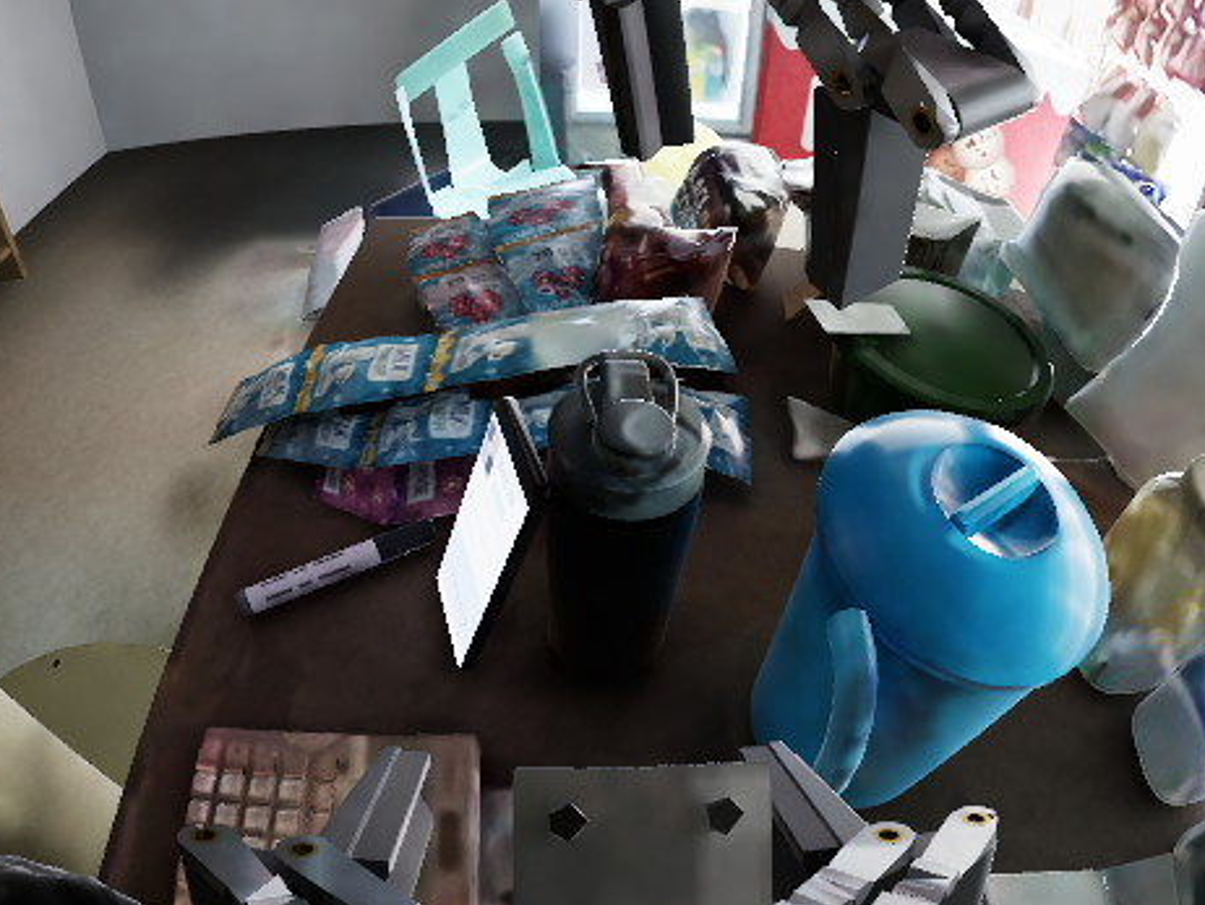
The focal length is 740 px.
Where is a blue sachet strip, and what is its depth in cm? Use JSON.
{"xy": [522, 340], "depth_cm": 51.9}
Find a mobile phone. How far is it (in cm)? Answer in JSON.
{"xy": [504, 475], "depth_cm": 35.7}
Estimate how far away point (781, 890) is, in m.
0.133
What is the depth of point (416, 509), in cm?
49.7
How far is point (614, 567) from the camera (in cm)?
33.0
